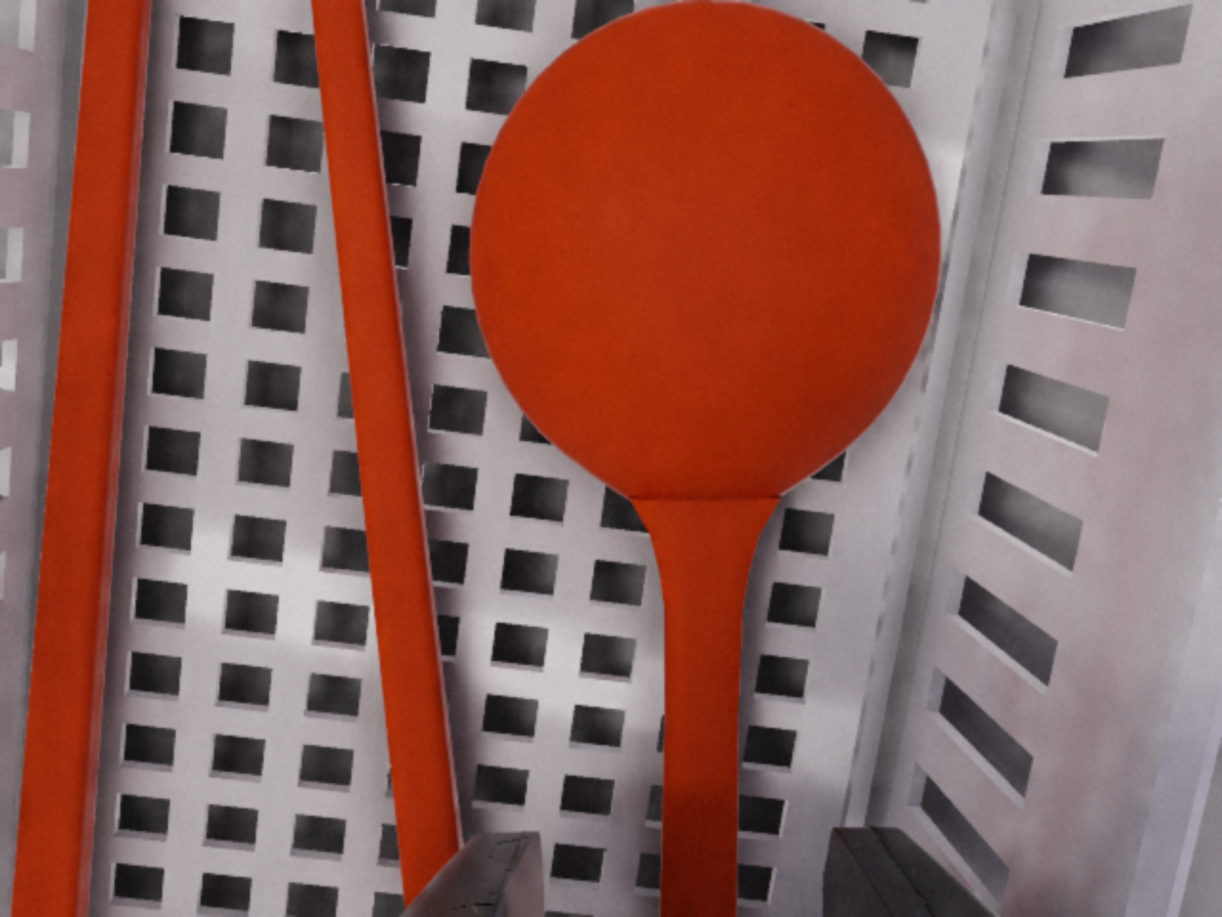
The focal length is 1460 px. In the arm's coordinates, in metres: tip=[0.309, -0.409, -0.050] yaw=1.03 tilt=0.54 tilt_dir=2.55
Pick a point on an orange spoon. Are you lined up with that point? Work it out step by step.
Orange spoon: pixel (678, 237)
Going straight down, the gripper lands at: (667, 708)
Offset right in the picture ≈ -0.001 m
Offset up in the picture ≈ 0.044 m
Picture right, in the arm's axes = (cos(yaw), sin(yaw)) = (cos(1.03), sin(1.03)) = (0.515, 0.857)
Picture up, in the arm's axes = (-sin(yaw), cos(yaw)) = (-0.857, 0.515)
Move = offset right * picture right + offset up * picture up = -0.001 * (0.515, 0.857) + 0.044 * (-0.857, 0.515) = (-0.038, 0.022) m
New position = tip + move = (0.309, -0.409) + (-0.038, 0.022) = (0.271, -0.387) m
Distance to move = sqrt((-0.038)^2 + 0.022^2) = 0.044 m
Lined up (within 0.02 m)? 0.044 >= 0.02, so no
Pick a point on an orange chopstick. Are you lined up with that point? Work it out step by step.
Orange chopstick: pixel (375, 256)
Going straight down, the gripper lands at: (667, 708)
Offset right in the picture ≈ -0.027 m
Offset up in the picture ≈ 0.042 m
Picture right, in the arm's axes = (cos(yaw), sin(yaw)) = (cos(1.03), sin(1.03)) = (0.515, 0.857)
Picture up, in the arm's axes = (-sin(yaw), cos(yaw)) = (-0.857, 0.515)
Move = offset right * picture right + offset up * picture up = -0.027 * (0.515, 0.857) + 0.042 * (-0.857, 0.515) = (-0.050, -0.002) m
New position = tip + move = (0.309, -0.409) + (-0.050, -0.002) = (0.259, -0.411) m
Distance to move = sqrt((-0.050)^2 + (-0.002)^2) = 0.050 m
Lined up (within 0.02 m)? 0.050 >= 0.02, so no
